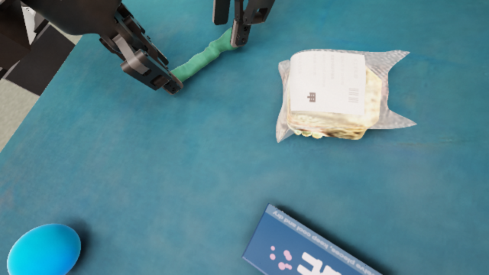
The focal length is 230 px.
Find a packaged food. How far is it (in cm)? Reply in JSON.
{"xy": [332, 92], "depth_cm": 21.6}
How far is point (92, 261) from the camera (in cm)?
27.6
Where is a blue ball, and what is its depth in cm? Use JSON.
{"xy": [56, 247], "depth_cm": 24.6}
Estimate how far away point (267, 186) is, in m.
0.261
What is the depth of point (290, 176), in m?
0.259
